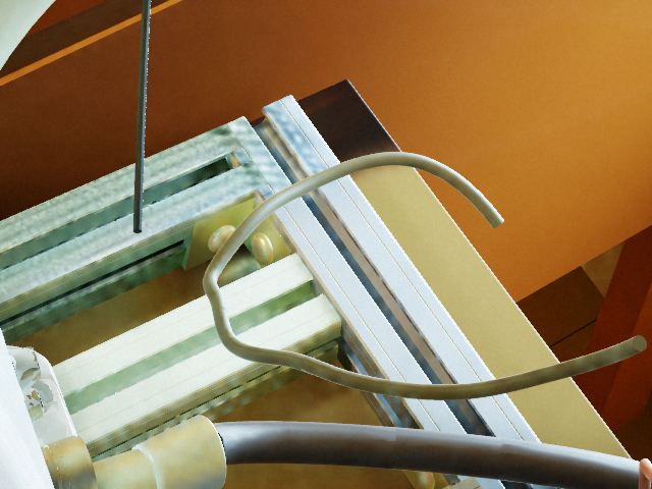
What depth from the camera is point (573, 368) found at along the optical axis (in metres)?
0.72

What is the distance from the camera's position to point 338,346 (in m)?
0.94

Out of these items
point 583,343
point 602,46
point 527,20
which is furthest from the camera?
point 583,343

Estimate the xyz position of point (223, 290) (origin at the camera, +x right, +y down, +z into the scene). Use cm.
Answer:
(-4.3, 2.0, 92.3)

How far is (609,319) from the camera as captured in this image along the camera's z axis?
166.8 cm

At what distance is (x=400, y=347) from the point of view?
2.994 feet

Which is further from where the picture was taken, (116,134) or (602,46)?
(602,46)

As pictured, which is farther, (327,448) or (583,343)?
(583,343)

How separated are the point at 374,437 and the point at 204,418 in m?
0.07

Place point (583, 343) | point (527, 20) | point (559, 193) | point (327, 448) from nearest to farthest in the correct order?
point (327, 448)
point (527, 20)
point (559, 193)
point (583, 343)

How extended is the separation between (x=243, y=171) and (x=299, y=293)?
6.0 centimetres

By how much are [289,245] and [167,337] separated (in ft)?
0.23

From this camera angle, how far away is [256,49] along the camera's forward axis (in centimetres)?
101.2

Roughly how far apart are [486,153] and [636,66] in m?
0.11

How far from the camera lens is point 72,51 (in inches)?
36.47

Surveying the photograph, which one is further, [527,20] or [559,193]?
[559,193]

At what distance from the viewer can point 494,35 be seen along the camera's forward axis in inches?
45.10

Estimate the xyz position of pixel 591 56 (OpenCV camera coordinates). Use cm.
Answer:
(15.0, -10.6, 123.6)

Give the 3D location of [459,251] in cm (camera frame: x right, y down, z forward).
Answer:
(6.0, 0.3, 98.7)

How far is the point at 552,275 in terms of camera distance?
4.771ft

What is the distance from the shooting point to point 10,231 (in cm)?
92.7

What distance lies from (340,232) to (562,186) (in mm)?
423

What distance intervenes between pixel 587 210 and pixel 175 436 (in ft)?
2.07
